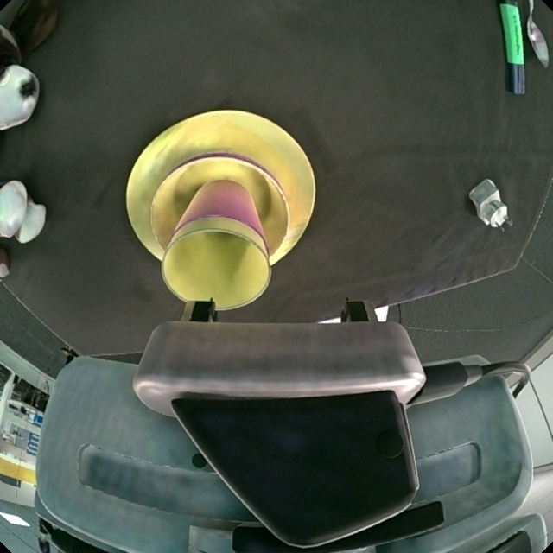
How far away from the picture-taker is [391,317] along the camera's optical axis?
1.511 m

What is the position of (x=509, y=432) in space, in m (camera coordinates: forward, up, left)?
(0.059, -0.059, -0.087)

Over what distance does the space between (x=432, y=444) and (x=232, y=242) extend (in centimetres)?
22.3

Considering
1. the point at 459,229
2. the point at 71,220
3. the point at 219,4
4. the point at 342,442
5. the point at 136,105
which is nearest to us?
the point at 342,442

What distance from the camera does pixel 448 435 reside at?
0.067 meters

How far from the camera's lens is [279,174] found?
9.68 inches

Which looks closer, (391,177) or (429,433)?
(429,433)

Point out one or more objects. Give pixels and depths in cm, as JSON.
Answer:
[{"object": "purple cup", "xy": [226, 204], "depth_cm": 17.8}, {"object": "white plug adapter", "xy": [486, 205], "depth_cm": 25.9}, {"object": "yellow cup", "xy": [232, 251], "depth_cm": 23.9}]

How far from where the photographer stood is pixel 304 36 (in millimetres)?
154

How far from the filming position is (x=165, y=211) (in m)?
0.221

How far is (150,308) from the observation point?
371 millimetres

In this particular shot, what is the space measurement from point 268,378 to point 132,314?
0.393m

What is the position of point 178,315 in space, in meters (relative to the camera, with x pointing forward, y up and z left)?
(0.390, -0.061, 0.153)

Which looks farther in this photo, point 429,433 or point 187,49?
point 187,49

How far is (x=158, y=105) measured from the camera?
0.183 meters

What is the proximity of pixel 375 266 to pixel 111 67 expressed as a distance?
391mm

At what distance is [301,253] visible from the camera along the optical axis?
32.6 centimetres

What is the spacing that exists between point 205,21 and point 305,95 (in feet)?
0.364
